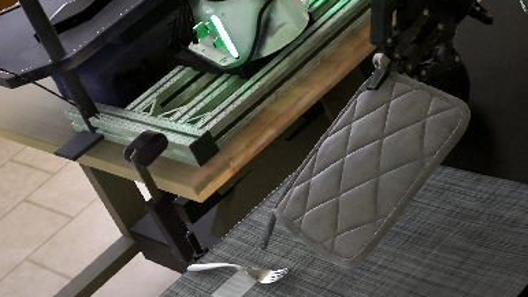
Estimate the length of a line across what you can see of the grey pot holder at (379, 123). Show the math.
Actual span ≈ 20.9 cm
Edges: (307, 246), (430, 86)
Span in the image = √((430 - 307)² + (246 - 86)²) = 202 px
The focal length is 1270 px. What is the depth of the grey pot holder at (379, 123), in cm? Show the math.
Depth = focal length × actual span / span in the image = 1270 × 20.9 / 202 = 131.4 cm
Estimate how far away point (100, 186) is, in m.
2.978
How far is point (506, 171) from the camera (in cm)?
145.9
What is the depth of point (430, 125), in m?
1.266
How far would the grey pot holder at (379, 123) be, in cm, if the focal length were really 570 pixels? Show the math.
Depth = focal length × actual span / span in the image = 570 × 20.9 / 202 = 59.0 cm
